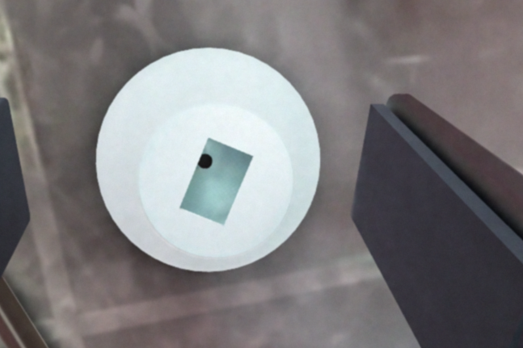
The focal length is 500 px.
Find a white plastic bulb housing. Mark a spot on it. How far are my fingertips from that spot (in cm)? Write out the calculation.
Where the fingertips would meet: at (191, 161), depth ≈ 8.1 cm
White plastic bulb housing: at (145, 207), depth ≈ 9.1 cm
Forward = object depth - fingertip depth = 9.1 - 8.1 = 1.0 cm
Right of the fingertips ≈ -0.9 cm
Down from the fingertips ≈ 0.8 cm
Total distance = sqrt(forward^2 + right^2 + down^2) = sqrt(1.0^2 + (-0.9)^2 + 0.8^2) = 1.6 cm
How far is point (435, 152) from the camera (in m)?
0.062
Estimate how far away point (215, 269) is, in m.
0.131
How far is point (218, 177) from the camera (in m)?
0.131
